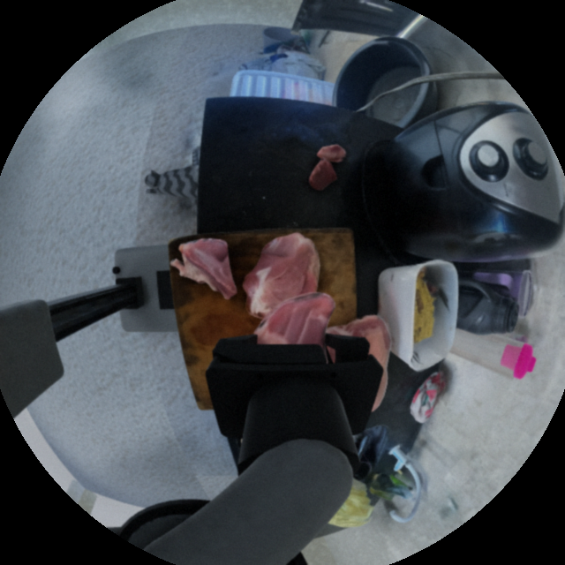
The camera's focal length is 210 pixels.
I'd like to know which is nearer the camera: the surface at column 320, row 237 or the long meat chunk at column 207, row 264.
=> The long meat chunk at column 207, row 264.
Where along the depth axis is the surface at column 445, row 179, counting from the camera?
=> 20.6 cm.
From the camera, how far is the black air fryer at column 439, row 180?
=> 22.4 cm.
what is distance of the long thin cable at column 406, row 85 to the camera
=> 15.7 cm.
